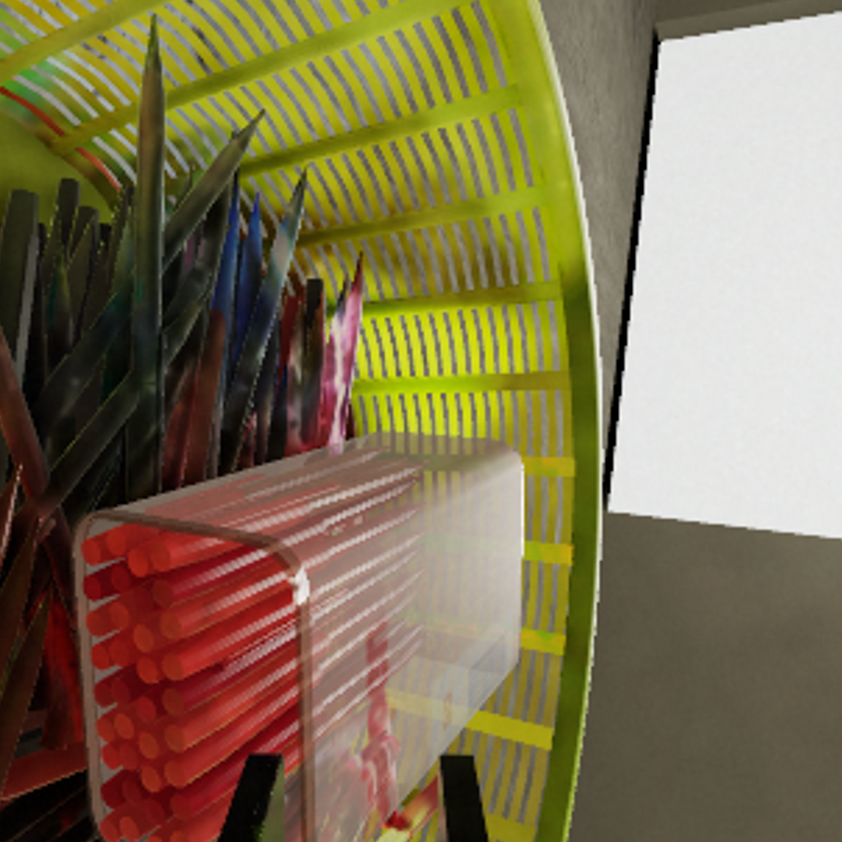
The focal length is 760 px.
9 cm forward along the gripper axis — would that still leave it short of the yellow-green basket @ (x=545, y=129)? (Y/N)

Y.

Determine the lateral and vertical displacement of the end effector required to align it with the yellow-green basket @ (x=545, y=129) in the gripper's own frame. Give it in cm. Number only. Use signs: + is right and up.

[5.4, 15.4]

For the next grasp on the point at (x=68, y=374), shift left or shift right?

left

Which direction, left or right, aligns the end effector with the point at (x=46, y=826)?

left

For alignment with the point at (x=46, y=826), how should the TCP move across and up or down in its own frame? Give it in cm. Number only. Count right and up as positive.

[-9.5, -5.1]

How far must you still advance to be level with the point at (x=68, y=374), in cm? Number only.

7.5

